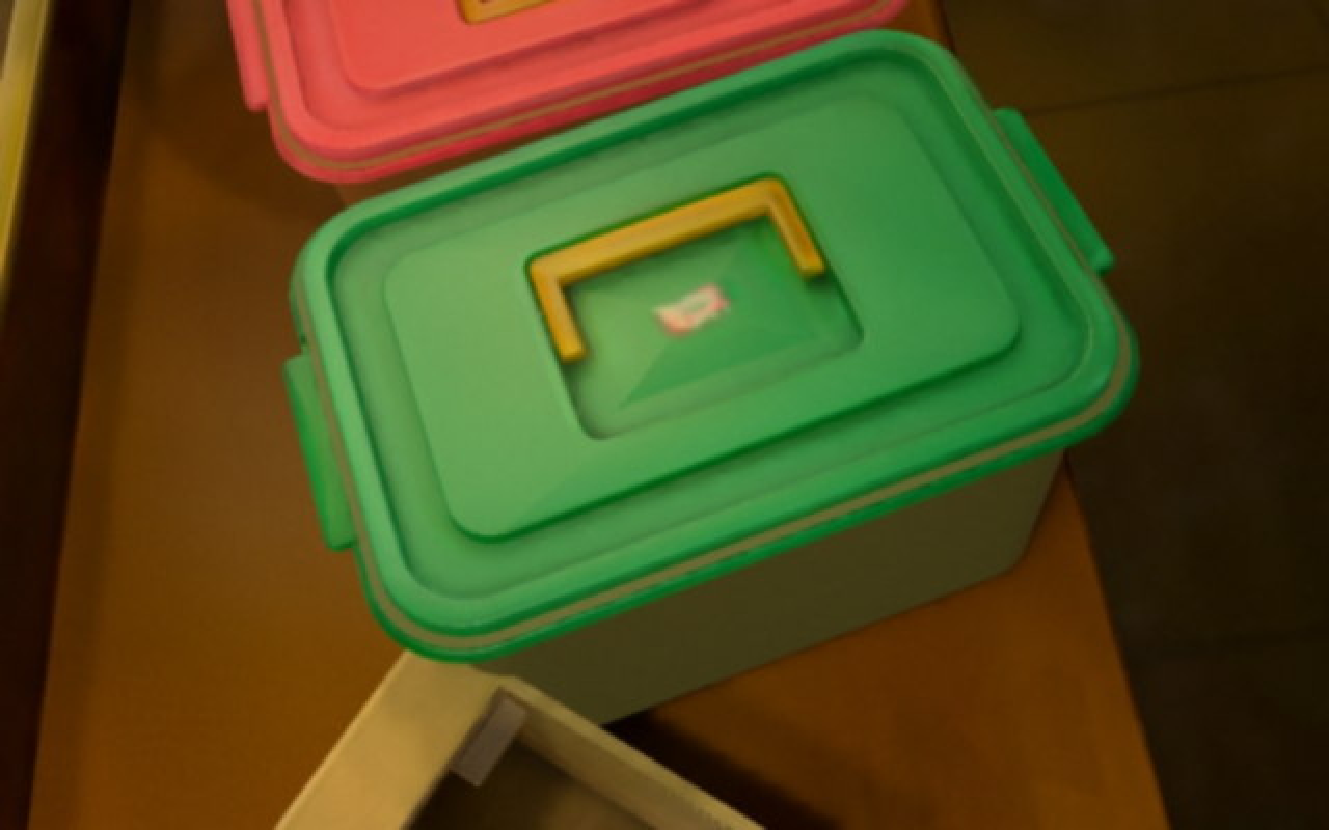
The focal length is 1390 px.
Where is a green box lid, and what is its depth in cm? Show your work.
Location: (572, 386)
Opposite edges: (308, 475), (1071, 191)
Size in the image = √((1071 − 308)² + (475 − 191)²) = 814 px
True size ≈ 36.1 cm
Depth = focal length × true size / size in the image = 1390 × 36.1 / 814 = 61.6 cm
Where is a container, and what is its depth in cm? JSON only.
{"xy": [302, 154], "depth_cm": 68.5}
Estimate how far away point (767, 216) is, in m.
0.642
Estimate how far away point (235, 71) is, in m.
1.018
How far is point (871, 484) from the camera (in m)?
0.557
